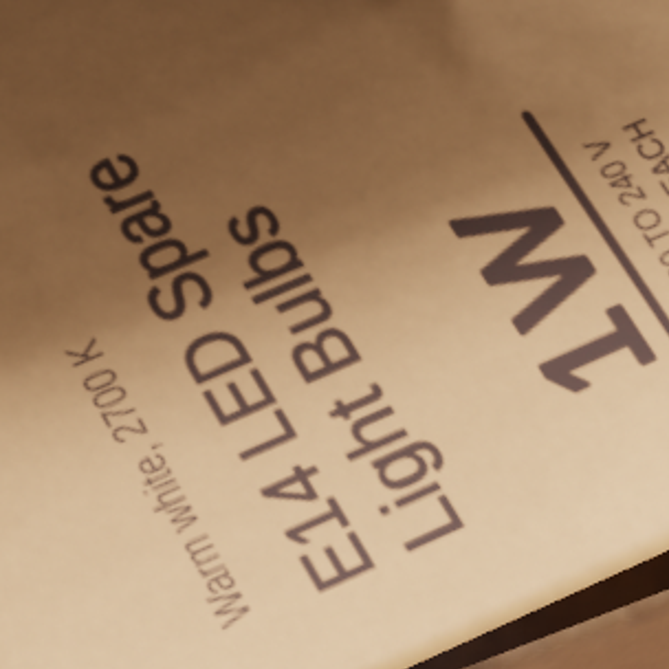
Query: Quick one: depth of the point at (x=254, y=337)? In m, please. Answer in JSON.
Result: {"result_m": 0.401}
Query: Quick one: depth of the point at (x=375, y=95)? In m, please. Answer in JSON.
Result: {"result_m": 0.416}
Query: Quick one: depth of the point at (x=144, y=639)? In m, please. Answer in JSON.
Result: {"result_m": 0.384}
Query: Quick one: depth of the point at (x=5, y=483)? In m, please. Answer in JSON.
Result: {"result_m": 0.392}
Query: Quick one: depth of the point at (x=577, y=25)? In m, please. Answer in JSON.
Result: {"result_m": 0.422}
